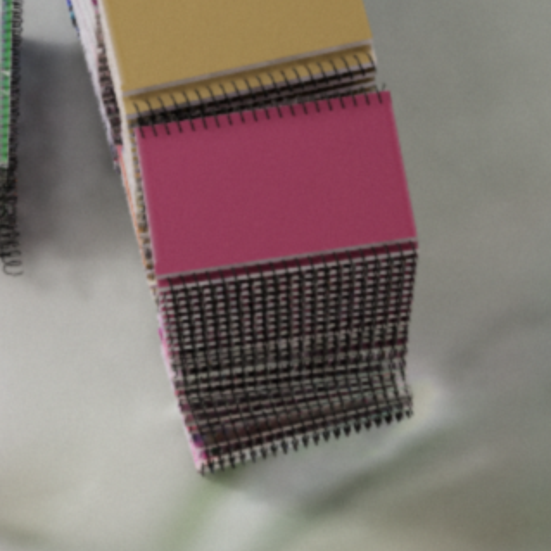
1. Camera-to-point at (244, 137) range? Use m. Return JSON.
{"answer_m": 1.22}
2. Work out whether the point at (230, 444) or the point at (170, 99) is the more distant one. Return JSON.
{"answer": "point at (230, 444)"}
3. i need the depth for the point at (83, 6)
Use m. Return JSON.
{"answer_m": 1.36}
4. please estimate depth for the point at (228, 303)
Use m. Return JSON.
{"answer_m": 1.23}
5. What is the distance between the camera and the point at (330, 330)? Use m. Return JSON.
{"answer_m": 1.30}
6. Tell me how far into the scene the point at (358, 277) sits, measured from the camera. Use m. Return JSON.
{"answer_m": 1.23}
